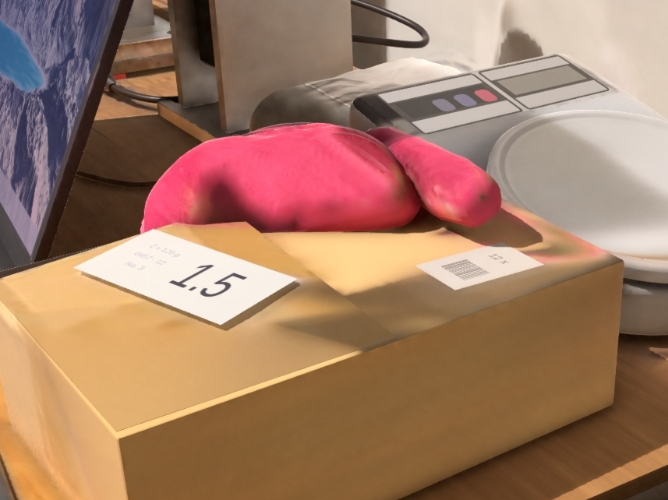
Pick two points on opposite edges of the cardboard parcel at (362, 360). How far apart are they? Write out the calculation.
Physical size ≈ 22.7 cm
Edges: (31, 452), (621, 290)
Apparent size = sqrt((621 - 31)^2 + (452 - 290)^2) = 612 px
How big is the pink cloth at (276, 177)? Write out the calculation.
Physical size ≈ 13.5 cm
Edges: (158, 180), (488, 173)
Apparent size = sqrt((488 - 158)^2 + (180 - 173)^2) = 330 px
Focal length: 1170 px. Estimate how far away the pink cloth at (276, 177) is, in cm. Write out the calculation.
Depth = focal length * physical size / apparent size = 1170 * 13.5 / 330 = 47.9 cm
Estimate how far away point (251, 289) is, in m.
0.419
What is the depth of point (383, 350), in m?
0.390
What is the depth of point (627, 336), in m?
0.537
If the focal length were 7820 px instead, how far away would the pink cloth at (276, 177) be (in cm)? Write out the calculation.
Depth = focal length * physical size / apparent size = 7820 * 13.5 / 330 = 319.9 cm
